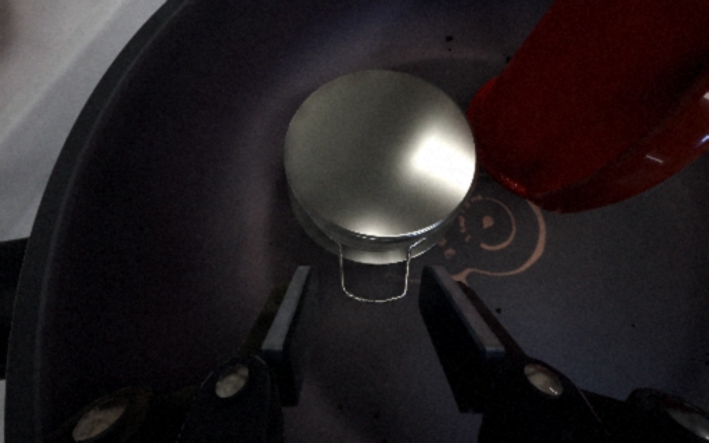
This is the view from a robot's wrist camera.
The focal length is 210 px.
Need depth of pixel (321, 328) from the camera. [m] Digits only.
0.098

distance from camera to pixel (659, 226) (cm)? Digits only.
11.1

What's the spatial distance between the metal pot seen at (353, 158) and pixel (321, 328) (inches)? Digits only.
3.1

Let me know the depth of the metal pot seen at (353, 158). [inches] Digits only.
3.4

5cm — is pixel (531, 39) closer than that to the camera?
No.

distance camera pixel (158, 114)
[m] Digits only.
0.079

